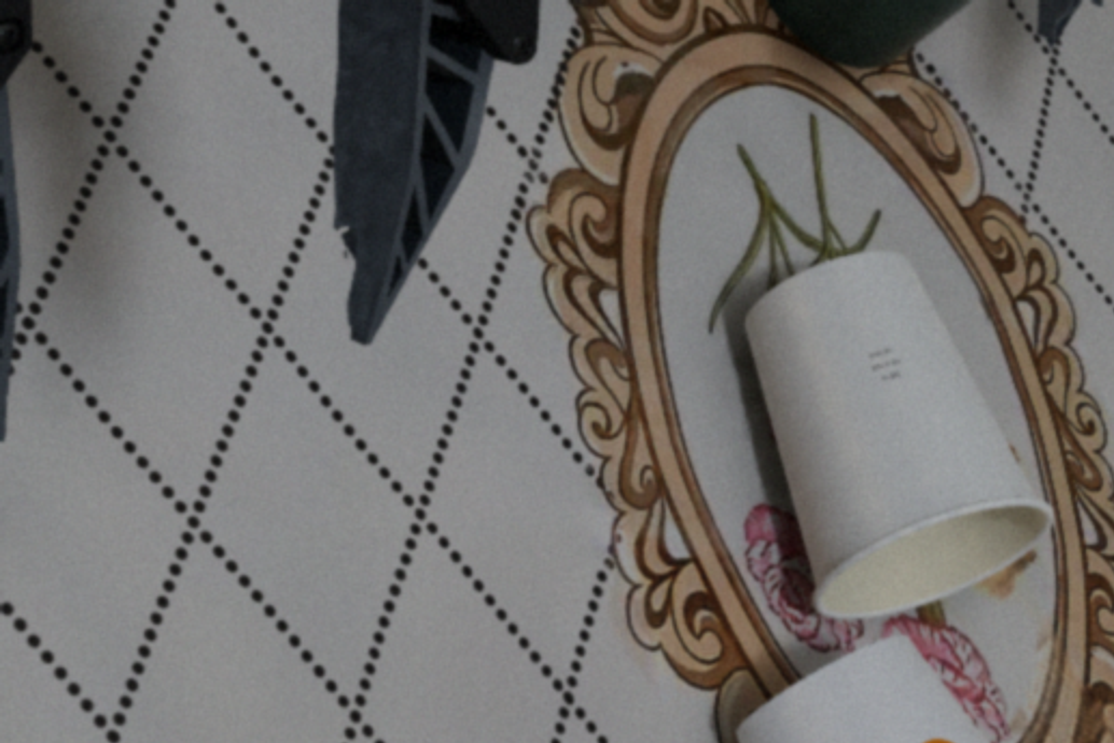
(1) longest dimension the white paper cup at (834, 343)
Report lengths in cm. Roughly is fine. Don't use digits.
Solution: Eleven centimetres
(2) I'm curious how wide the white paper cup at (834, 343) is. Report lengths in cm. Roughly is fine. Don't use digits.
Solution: Six centimetres
